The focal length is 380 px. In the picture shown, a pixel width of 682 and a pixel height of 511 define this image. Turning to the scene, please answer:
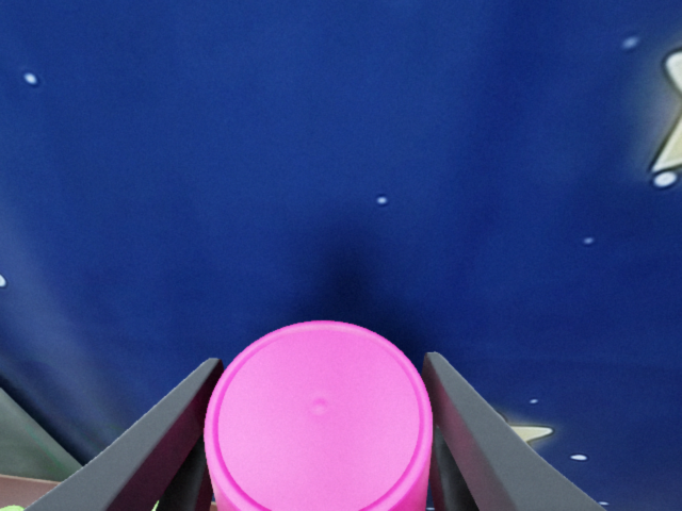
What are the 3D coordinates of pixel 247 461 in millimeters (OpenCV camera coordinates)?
(-16, 35, 64)

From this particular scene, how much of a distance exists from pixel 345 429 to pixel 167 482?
30mm

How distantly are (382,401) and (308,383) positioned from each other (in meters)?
0.01

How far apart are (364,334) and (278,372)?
20 mm

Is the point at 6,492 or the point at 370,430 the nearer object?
the point at 370,430

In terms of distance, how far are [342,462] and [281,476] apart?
0.01 meters

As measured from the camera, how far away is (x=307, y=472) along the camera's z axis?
0.06m

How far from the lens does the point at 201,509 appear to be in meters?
0.08

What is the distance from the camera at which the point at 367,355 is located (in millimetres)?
81

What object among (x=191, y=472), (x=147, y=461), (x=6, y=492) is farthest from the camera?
(x=6, y=492)

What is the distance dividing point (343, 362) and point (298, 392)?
0.01m

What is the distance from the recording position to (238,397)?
0.240 feet

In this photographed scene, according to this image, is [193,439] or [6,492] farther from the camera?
[6,492]

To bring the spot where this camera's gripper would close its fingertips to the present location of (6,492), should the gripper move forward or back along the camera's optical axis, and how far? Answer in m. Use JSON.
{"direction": "forward", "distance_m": 0.338}

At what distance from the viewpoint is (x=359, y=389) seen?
0.246ft

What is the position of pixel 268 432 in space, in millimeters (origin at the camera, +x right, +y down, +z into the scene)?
(-13, 32, 68)

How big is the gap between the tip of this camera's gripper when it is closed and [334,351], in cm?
1.1

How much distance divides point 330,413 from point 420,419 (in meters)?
0.02

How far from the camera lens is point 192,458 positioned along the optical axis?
7.7 centimetres

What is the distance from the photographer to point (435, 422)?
75 mm

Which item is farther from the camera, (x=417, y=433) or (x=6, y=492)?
(x=6, y=492)

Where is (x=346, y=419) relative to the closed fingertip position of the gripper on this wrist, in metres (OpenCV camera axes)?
(0.005, 0.002, -0.019)

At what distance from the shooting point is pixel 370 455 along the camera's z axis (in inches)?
2.56

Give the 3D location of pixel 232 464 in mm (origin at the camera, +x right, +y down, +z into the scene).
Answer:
(-18, 35, 64)

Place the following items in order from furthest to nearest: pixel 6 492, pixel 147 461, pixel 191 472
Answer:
pixel 6 492
pixel 191 472
pixel 147 461

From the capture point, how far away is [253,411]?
71 mm

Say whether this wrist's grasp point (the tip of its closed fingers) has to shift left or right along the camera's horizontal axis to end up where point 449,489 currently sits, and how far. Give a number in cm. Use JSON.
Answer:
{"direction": "right", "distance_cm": 2.4}
